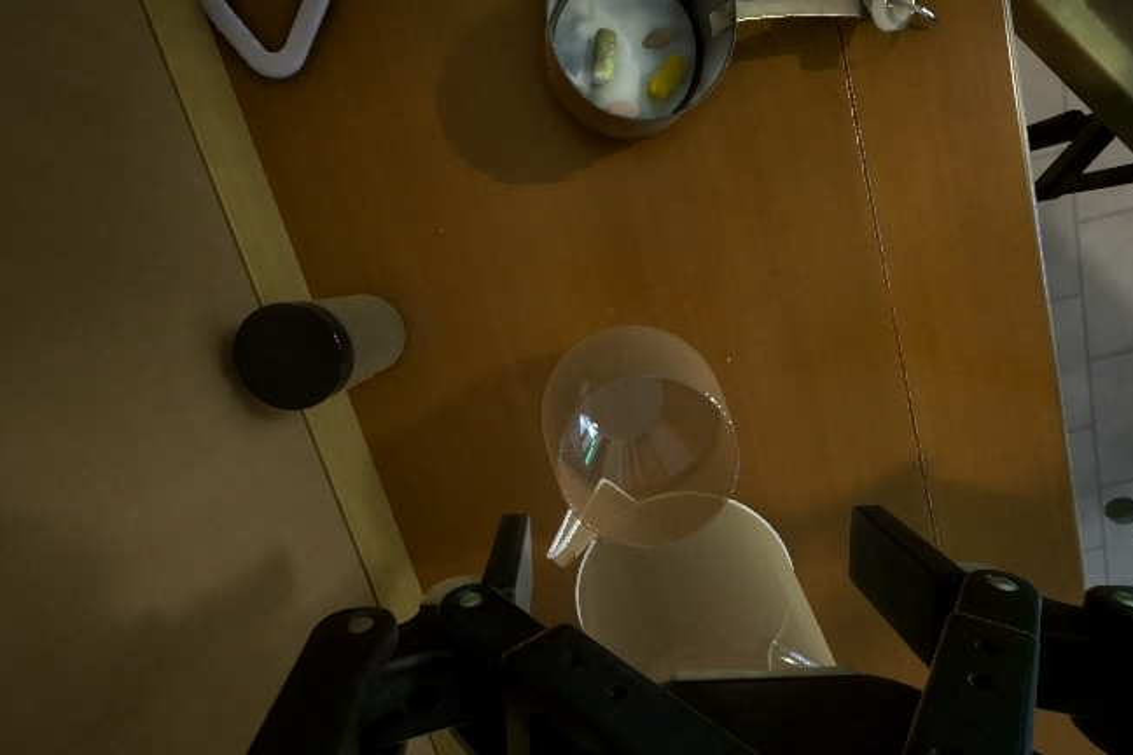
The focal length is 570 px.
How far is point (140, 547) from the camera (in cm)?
18.0
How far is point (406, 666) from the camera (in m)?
0.098
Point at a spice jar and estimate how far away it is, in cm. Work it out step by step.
Pixel: (389, 338)
Endpoints: (348, 295), (378, 372)
Size in the image = sqrt((378 - 348)**2 + (372 - 295)**2) = 83 px
Physical size ~ 4.0 cm
Depth = focal length * physical size / size in the image = 570 * 4.0 / 83 = 27.5 cm
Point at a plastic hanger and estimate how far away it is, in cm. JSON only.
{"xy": [310, 18], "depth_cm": 27.8}
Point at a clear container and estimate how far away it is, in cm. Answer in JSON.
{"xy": [635, 425], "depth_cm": 31.7}
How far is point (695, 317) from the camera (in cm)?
31.3
